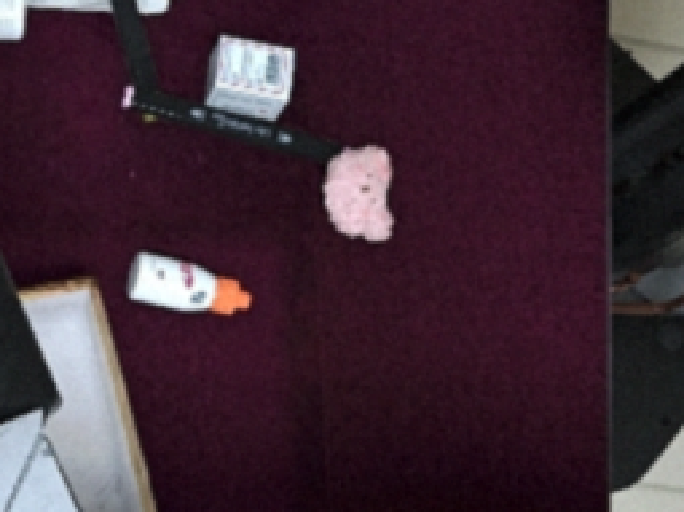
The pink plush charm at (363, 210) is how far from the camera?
0.811 m

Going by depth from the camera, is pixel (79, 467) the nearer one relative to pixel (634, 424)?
Yes

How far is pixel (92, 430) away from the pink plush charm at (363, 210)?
0.211 m

